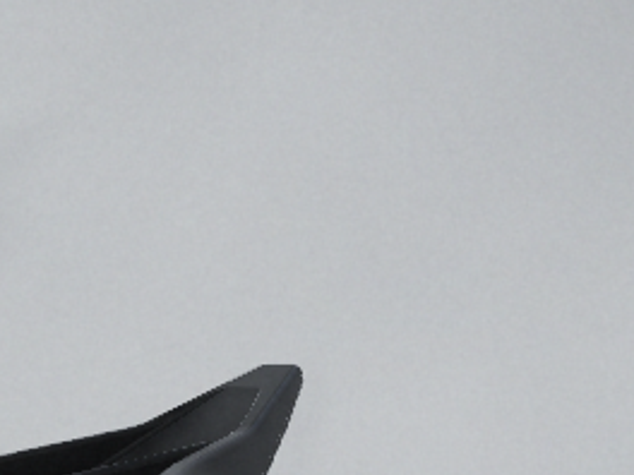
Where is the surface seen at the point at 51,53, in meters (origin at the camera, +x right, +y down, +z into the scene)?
(-0.120, -0.083, 0.689)

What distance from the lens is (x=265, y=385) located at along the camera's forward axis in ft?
0.843

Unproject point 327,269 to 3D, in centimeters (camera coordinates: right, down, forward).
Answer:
(0.4, 1.3, 59.9)

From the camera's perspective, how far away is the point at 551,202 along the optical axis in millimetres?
618

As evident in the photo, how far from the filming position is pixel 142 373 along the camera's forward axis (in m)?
0.569

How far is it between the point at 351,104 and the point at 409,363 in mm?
140

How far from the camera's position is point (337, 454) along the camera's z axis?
1.777ft

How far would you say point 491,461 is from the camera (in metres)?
0.538

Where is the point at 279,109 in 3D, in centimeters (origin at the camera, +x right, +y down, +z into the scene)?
(-1.6, -5.5, 65.9)

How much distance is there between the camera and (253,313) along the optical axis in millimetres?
586

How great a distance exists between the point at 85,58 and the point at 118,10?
1.34 inches

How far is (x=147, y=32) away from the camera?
0.696m

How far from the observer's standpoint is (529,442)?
543 mm

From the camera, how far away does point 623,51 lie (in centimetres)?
67.4

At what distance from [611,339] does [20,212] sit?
0.242 m
